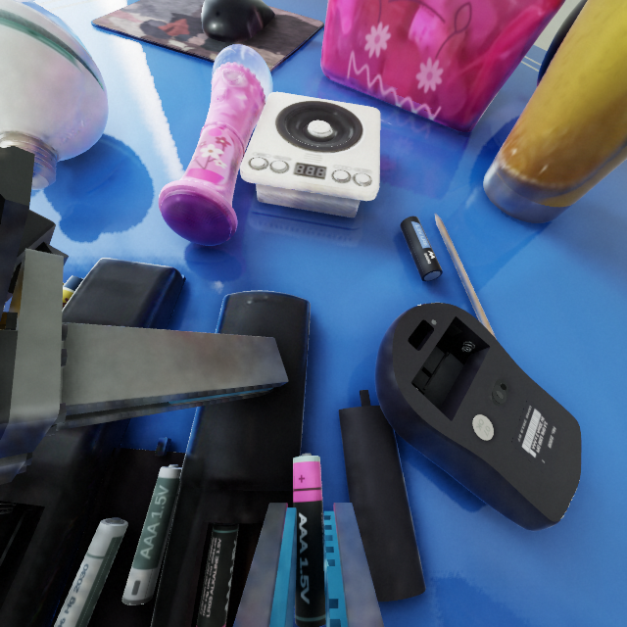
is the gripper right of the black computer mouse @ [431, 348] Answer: No.
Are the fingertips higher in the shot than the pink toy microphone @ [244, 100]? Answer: No.
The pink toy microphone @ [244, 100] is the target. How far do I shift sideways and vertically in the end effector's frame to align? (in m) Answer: left by 0.052 / up by 0.241
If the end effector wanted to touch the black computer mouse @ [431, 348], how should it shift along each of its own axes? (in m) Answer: right by 0.054 / up by 0.058 / forward by 0.033
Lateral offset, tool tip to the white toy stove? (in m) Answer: right by 0.003
